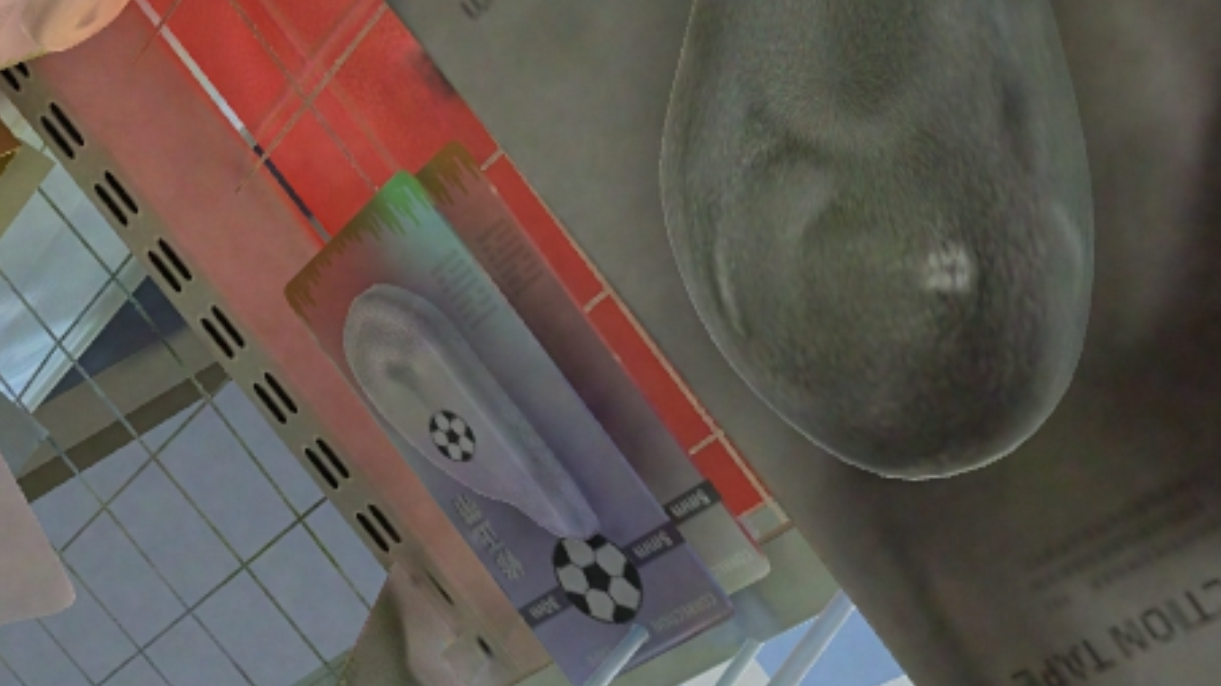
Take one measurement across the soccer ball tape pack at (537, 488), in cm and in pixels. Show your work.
Physical size ≈ 16.2 cm
Opposite edges: (343, 228), (661, 655)
Size in the image = sqrt((661 - 343)^2 + (655 - 228)^2) = 532 px
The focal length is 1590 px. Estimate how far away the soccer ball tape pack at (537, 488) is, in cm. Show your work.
Distance from the camera = focal length * physical size / size in the image = 1590 * 16.2 / 532 = 48.4 cm
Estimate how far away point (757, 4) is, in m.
0.181
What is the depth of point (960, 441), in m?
0.195
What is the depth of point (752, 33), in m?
0.183
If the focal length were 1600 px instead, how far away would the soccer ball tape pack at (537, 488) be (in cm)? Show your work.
Distance from the camera = focal length * physical size / size in the image = 1600 * 16.2 / 532 = 48.7 cm
